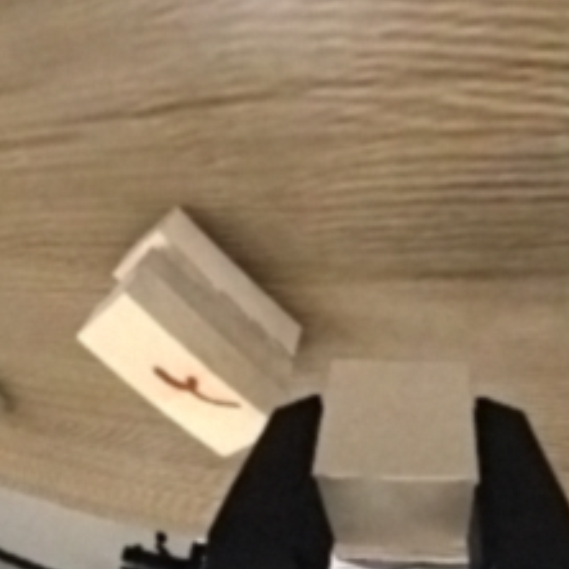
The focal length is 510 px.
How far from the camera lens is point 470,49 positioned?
11.4 cm

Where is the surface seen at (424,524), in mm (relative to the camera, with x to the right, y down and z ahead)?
(25, 48, 92)

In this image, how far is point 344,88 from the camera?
0.129 meters

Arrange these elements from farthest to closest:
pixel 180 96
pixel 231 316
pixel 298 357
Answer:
1. pixel 298 357
2. pixel 231 316
3. pixel 180 96

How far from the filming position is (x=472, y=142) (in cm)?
12.9

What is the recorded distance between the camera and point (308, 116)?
0.448 ft

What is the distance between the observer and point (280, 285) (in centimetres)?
17.6

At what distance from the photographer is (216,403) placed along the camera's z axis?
151mm

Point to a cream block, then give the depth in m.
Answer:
(398,462), 0.085 m

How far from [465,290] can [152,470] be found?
0.706ft

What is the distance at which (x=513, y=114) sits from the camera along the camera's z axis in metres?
0.121

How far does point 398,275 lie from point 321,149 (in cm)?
4.8

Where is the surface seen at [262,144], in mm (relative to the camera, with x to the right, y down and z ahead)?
(-7, -40, 145)

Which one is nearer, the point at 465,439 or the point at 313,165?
the point at 465,439

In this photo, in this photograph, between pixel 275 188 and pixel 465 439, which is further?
pixel 275 188

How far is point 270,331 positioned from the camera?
6.73 inches

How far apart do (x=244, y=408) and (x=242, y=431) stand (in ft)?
0.038

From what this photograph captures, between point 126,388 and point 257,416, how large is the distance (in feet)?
0.361
